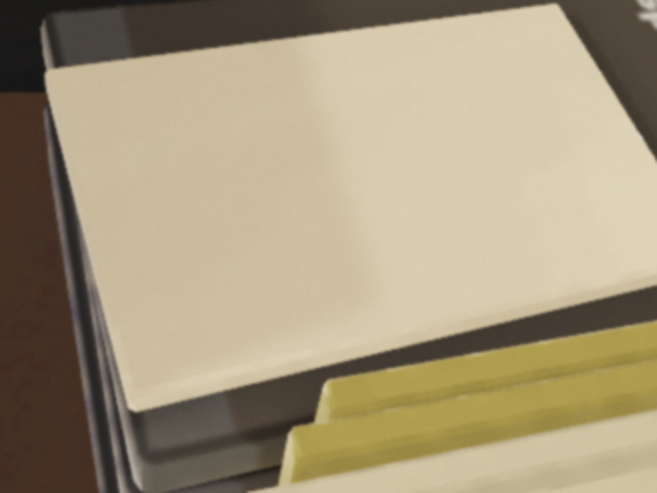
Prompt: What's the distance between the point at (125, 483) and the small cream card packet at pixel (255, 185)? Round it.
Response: 2 inches

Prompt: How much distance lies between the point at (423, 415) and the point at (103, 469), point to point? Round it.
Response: 2 inches

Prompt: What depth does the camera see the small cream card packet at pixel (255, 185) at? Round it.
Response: 6 inches

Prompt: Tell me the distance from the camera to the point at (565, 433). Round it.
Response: 5 inches

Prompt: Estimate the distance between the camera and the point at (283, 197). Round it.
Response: 6 inches

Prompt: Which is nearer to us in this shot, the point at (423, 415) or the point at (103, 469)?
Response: the point at (423, 415)

